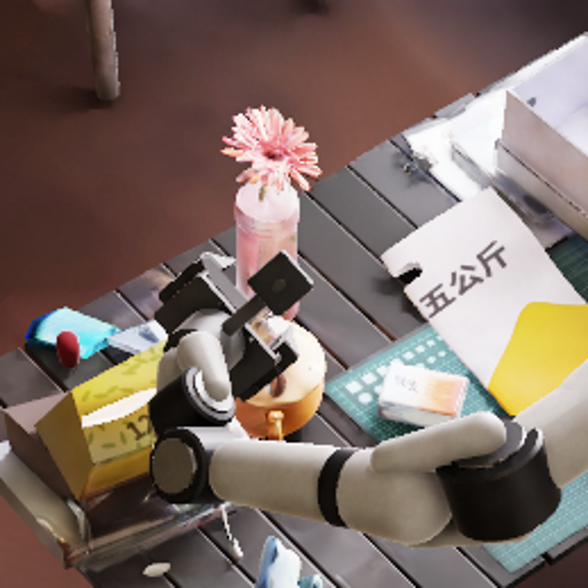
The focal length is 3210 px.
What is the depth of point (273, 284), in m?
2.706
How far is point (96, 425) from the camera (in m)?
2.904
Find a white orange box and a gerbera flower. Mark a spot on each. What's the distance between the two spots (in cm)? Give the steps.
White orange box: at (398, 402), depth ~ 310.8 cm
Gerbera flower: at (266, 155), depth ~ 305.4 cm
Offset in the image plane ~ 26.6 cm
Depth offset = 310.8 - 305.4 = 5.4 cm
Distance = sqrt(offset in the image plane**2 + depth offset**2) = sqrt(26.6**2 + 5.4**2) = 27.1 cm
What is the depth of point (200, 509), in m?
3.026
